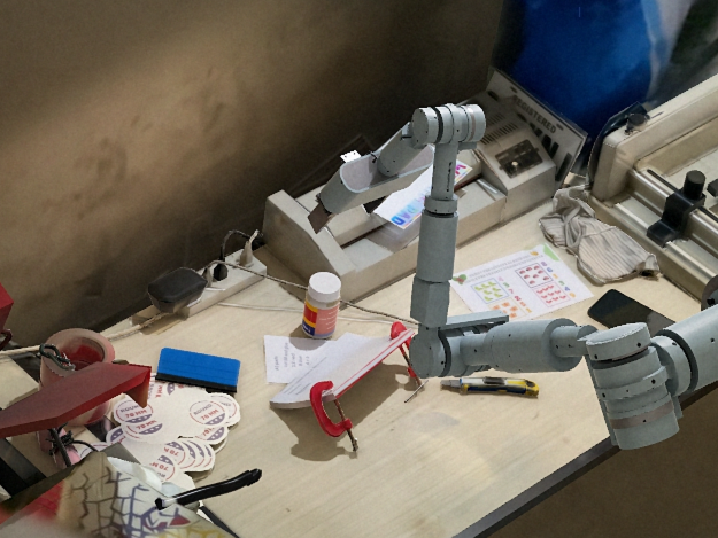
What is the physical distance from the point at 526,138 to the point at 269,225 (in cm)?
50.6

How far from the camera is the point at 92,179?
4.633 m

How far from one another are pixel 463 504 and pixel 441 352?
49.4 cm

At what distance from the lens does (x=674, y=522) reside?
17.777ft

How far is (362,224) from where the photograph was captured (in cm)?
472.7

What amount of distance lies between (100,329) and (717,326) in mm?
1240

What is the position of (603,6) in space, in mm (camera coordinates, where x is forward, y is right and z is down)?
(4856, 425, -456)

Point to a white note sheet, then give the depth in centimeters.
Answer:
(280, 360), 459.2 centimeters

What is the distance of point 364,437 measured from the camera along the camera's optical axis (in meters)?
4.493

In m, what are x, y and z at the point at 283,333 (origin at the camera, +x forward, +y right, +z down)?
(4.647, -0.126, 0.107)

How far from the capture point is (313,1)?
4.850 meters

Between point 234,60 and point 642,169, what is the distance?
748 mm

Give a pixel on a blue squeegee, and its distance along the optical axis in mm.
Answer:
(180, 371), 4543 mm

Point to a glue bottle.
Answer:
[317,314]

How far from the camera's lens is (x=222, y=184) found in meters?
4.956

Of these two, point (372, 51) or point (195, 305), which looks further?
point (372, 51)

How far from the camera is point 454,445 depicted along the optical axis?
4503mm

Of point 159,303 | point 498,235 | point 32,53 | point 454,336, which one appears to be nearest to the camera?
point 454,336

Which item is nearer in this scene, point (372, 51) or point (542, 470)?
point (542, 470)

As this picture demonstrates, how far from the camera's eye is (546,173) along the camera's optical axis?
4.922 metres

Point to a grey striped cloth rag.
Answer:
(580, 229)
